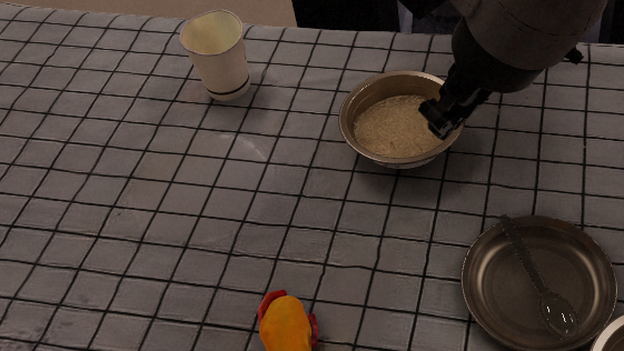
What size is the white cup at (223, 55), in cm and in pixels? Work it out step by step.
Actual span ≈ 10.3 cm
Edges: (200, 14), (244, 92)
Span in pixels = √((244 − 200)² + (92 − 14)²) = 90 px
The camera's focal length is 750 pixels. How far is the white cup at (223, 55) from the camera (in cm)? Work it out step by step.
Distance = focal length × actual span ÷ span in pixels = 750 × 10.3 ÷ 90 = 85.8 cm
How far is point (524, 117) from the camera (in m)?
0.837
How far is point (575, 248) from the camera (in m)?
0.712
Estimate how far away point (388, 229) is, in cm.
74.4
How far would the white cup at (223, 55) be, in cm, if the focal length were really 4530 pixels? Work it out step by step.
Distance = focal length × actual span ÷ span in pixels = 4530 × 10.3 ÷ 90 = 518.4 cm
